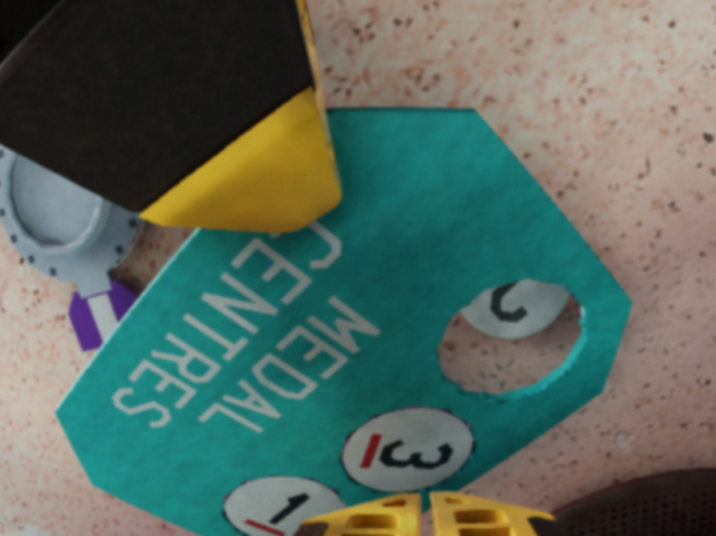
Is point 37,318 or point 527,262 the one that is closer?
point 527,262

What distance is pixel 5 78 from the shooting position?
74mm

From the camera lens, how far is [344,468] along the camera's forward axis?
0.17 meters

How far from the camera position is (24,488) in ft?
0.79

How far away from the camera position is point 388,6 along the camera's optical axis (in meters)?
0.17

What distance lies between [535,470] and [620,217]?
0.10m

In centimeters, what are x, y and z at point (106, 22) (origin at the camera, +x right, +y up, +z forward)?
(-3.7, 3.5, 7.2)

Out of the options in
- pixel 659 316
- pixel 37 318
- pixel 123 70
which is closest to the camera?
pixel 123 70

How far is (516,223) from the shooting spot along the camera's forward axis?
0.13m

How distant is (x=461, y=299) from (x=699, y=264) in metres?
0.10

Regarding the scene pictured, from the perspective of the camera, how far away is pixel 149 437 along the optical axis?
6.07 inches

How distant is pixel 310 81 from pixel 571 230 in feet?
0.25

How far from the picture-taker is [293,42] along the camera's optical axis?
77 millimetres

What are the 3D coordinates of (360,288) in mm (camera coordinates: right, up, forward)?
(1, -5, 133)

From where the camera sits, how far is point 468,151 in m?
0.12

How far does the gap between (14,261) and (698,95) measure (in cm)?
26.2

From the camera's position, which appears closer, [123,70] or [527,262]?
[123,70]
